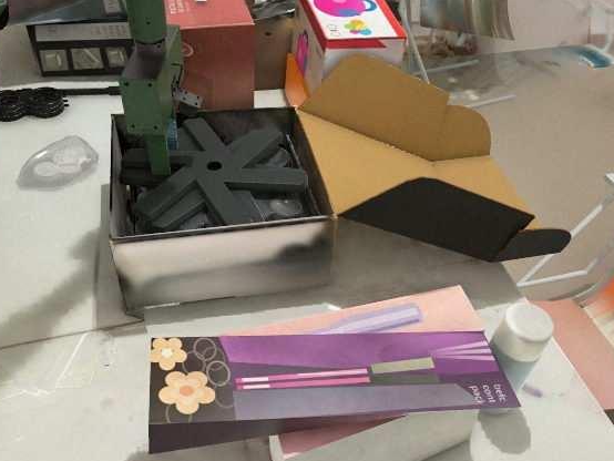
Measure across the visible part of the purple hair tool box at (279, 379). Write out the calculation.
Real size ≈ 34.1 cm
Edges: (149, 396), (494, 352)
Size in pixels = √((494 - 149)² + (396 - 352)²) = 348 px
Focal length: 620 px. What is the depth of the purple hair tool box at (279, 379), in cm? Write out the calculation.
Depth = focal length × real size / size in pixels = 620 × 34.1 / 348 = 60.8 cm
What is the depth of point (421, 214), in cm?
78.0
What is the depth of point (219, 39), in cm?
88.4
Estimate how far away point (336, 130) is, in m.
0.970
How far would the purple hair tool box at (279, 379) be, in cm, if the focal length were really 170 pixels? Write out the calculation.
Depth = focal length × real size / size in pixels = 170 × 34.1 / 348 = 16.7 cm
